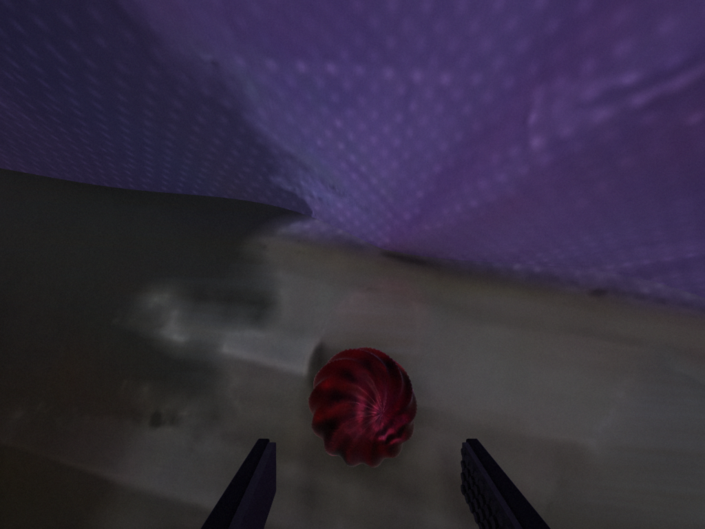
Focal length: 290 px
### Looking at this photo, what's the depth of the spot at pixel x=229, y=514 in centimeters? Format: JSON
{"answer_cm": 8.0}

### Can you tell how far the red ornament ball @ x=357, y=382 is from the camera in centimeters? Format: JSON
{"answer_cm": 14.2}

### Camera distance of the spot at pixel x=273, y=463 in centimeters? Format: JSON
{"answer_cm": 11.1}

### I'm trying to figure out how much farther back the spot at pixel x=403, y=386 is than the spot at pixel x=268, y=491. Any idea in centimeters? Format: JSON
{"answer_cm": 4.5}

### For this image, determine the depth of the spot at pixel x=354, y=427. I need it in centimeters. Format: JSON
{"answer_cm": 13.5}

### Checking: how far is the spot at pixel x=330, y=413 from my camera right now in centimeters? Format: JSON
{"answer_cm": 14.0}

